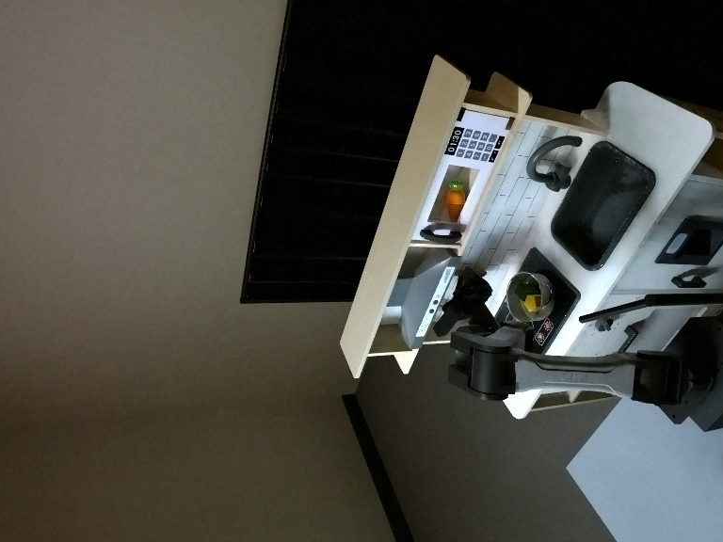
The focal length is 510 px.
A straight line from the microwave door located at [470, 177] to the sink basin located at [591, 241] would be 37 cm long.
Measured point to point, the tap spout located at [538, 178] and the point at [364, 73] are 79 cm apart.
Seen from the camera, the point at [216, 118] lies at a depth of 210 cm.
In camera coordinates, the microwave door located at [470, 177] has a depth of 97 cm.
